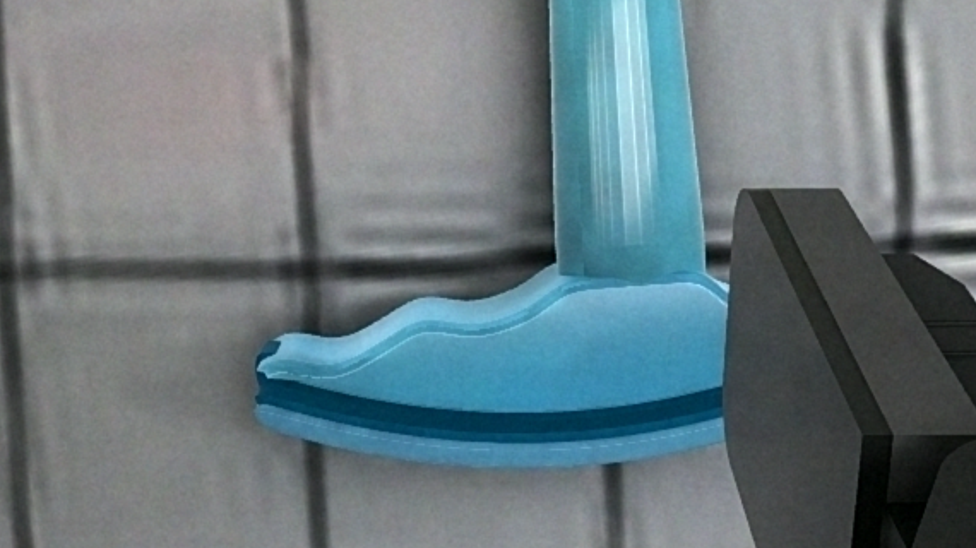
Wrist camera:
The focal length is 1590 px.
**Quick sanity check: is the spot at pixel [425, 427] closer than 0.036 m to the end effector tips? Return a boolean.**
False

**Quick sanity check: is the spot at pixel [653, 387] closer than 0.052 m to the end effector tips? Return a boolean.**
False

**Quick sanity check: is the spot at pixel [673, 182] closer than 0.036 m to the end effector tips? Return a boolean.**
False

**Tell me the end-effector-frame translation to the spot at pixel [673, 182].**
Right 0.034 m, then down 0.016 m, then forward 0.068 m

